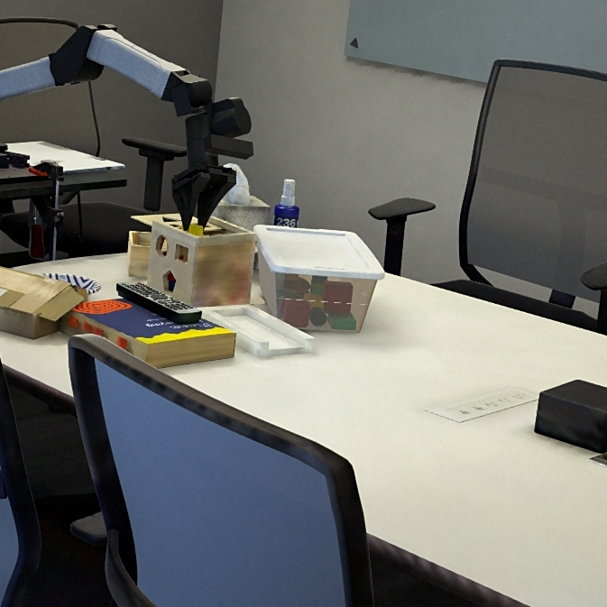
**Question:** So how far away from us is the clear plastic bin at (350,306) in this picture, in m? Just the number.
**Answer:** 3.00

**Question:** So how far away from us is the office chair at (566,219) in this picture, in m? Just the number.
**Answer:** 4.05

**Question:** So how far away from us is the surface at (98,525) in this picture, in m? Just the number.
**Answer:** 2.27

